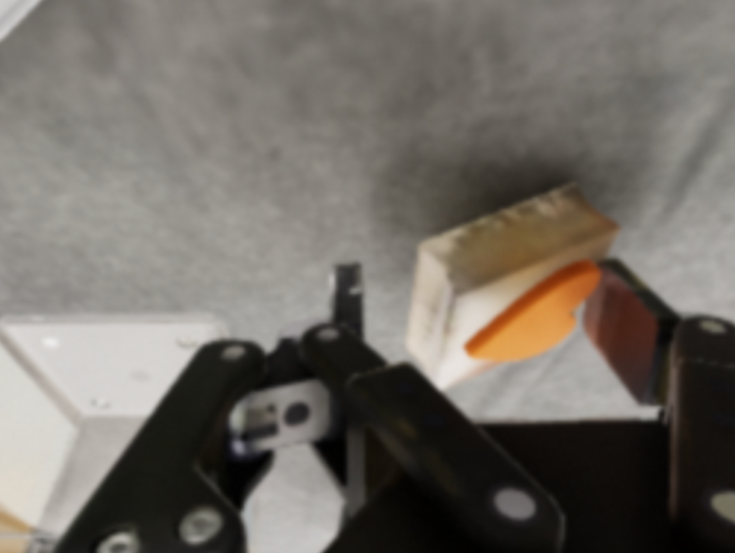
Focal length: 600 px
So which is further, the point at (615, 480) or the point at (648, 330)? -> the point at (648, 330)
Is the tan wooden block at (524, 266) further back in the scene than the point at (416, 395)? (Y/N) -> Y
Please report the distance between the lens and the point at (221, 22). -> approx. 12.5 centimetres
Is the point at (474, 519) nearer to the point the photo was taken from than the point at (674, 98)? (Y/N) -> Y
Less than 30 centimetres from the camera: is that where the point at (130, 189) is? (Y/N) -> Y
Straight-line distance, the tan wooden block at (524, 266) to the point at (474, 519)? -> approx. 8.3 centimetres
